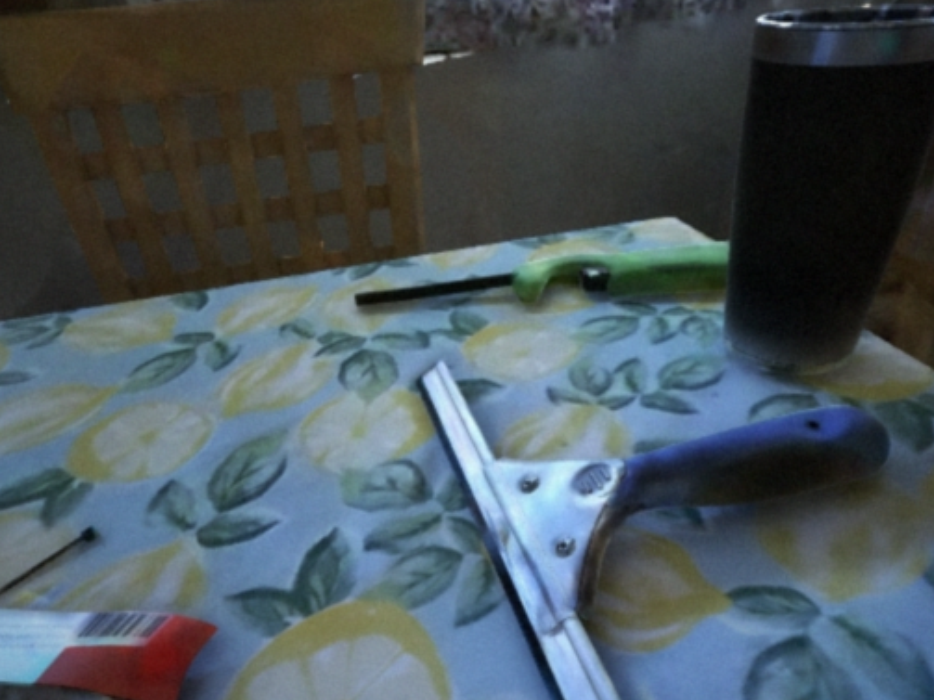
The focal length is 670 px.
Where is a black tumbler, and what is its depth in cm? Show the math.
Position in the image: (799, 246)
Edges: (812, 374), (861, 31)
Apparent size = sqrt((861 - 812)^2 + (374 - 31)^2) = 346 px
Actual size ≈ 16.5 cm
Distance from the camera = focal length * actual size / apparent size = 670 * 16.5 / 346 = 32.0 cm
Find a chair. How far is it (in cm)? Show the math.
Position in the image: (62, 64)
Edges: (44, 160), (415, 112)
Apparent size = sqrt((415 - 44)^2 + (160 - 112)^2) = 374 px
Actual size ≈ 37.6 cm
Distance from the camera = focal length * actual size / apparent size = 670 * 37.6 / 374 = 67.4 cm
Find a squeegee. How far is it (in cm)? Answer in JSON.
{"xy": [543, 511], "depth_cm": 26.7}
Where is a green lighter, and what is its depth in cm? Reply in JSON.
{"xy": [674, 262], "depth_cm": 47.2}
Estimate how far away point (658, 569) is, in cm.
26.2
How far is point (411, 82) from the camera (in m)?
0.664
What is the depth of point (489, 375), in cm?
39.3
